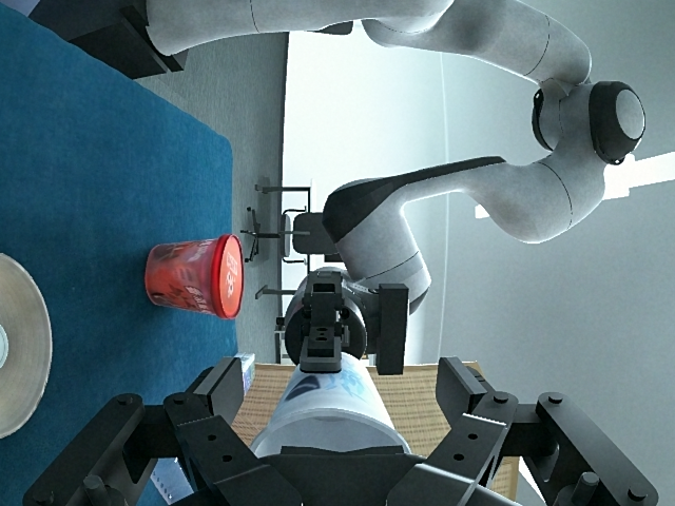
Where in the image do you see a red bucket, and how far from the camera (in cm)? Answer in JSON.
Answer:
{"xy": [169, 286], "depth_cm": 40.1}

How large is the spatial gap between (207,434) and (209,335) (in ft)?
2.10

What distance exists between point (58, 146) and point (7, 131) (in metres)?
0.07

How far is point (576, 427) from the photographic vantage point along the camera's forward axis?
2.62 inches

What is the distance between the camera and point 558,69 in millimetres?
339

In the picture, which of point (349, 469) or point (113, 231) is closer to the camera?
point (349, 469)

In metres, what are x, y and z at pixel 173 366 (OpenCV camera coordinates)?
(-0.267, 0.184, 0.476)

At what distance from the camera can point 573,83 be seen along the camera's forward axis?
0.36m

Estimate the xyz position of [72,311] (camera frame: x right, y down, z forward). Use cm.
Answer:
(-26.3, 5.8, 25.4)

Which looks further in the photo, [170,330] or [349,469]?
[170,330]

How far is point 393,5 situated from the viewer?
293 millimetres

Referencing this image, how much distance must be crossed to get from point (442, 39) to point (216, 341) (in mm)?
714

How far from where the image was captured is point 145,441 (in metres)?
0.08

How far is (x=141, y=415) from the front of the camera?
8.2 cm

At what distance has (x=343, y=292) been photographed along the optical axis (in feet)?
1.09

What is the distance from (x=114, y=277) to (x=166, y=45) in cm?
31.1

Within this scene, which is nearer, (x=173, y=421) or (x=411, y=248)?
(x=173, y=421)

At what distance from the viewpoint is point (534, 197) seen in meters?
0.37
